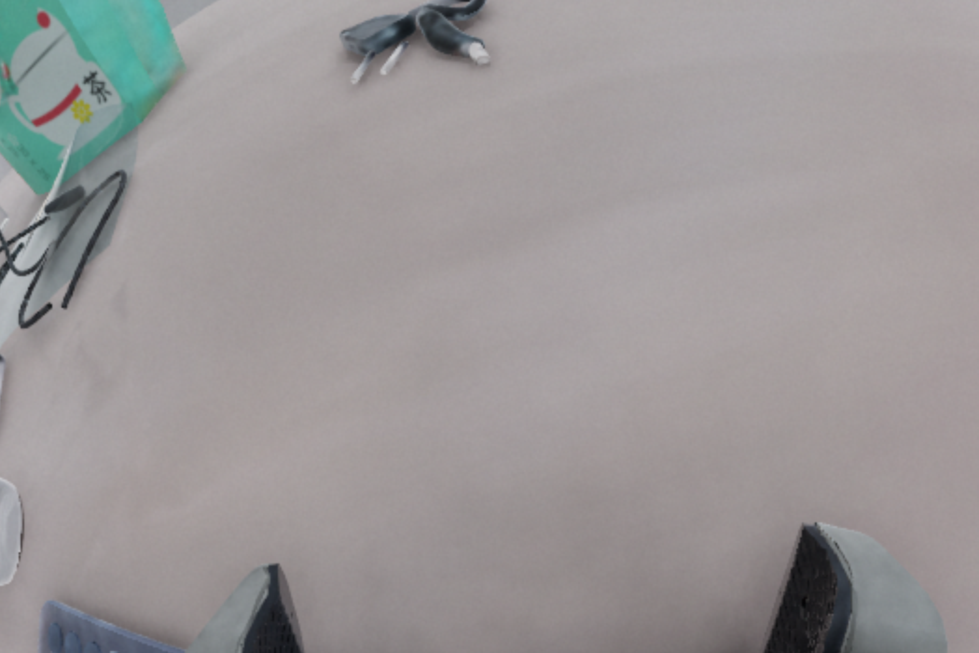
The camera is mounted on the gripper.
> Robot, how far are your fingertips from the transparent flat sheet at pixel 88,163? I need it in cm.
43.6 cm
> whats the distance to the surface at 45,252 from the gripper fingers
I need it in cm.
40.9 cm
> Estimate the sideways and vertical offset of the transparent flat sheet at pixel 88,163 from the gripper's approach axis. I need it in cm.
35.8 cm left, then 16.0 cm up
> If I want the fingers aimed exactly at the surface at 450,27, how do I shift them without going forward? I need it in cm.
5.0 cm left, then 18.8 cm up
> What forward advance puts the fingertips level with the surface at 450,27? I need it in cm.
17.4 cm
